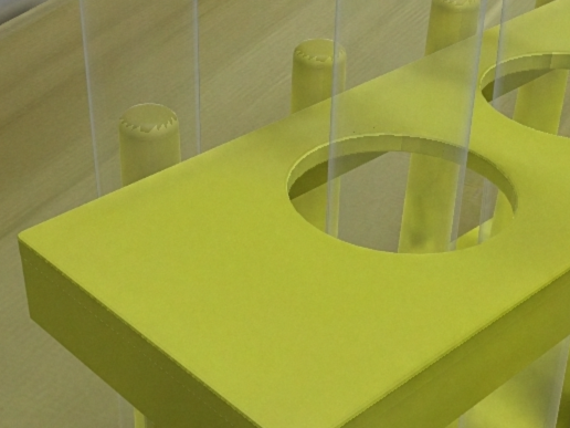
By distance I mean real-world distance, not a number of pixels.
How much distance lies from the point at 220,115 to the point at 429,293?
22.6 centimetres

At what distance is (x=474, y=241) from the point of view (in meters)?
0.237

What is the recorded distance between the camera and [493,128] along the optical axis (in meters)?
0.116

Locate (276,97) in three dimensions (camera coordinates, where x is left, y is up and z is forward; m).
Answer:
(0.003, 0.036, 0.322)

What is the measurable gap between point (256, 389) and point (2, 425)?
0.134m

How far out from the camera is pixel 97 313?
89 mm

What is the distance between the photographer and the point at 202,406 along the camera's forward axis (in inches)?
3.22

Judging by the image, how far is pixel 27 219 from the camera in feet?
0.857

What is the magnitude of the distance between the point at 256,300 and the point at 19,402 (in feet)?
0.429

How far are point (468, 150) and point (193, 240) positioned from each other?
3.4 centimetres

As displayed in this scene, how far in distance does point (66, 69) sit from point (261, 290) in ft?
0.855

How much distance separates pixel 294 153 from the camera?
0.363ft

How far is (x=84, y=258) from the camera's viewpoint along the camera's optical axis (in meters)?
0.094

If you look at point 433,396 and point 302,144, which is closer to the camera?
point 433,396

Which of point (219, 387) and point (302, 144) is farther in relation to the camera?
point (302, 144)

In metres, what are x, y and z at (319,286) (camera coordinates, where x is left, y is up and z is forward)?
(-0.003, -0.006, 0.091)

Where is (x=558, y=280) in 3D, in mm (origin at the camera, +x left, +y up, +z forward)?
(-25, -6, 94)

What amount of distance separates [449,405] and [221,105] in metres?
0.235

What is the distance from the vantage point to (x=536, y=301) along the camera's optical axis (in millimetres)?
92

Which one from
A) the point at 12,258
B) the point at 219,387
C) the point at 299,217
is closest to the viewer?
the point at 219,387

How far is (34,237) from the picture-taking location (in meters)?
0.096

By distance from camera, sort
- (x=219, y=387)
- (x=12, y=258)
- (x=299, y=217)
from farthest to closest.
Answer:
(x=12, y=258) > (x=299, y=217) > (x=219, y=387)
